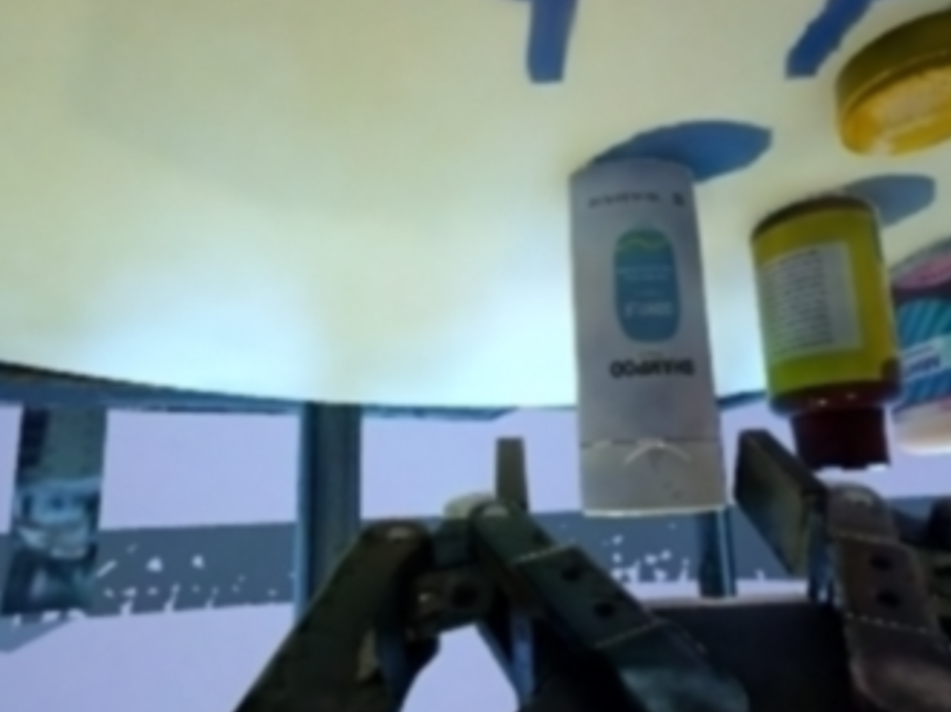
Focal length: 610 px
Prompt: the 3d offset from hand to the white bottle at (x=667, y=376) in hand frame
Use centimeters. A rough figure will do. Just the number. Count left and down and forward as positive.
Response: [-2, -1, +3]

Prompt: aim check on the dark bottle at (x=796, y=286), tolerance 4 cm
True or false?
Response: False.

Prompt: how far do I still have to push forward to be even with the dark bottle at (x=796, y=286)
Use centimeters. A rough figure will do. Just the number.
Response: 8

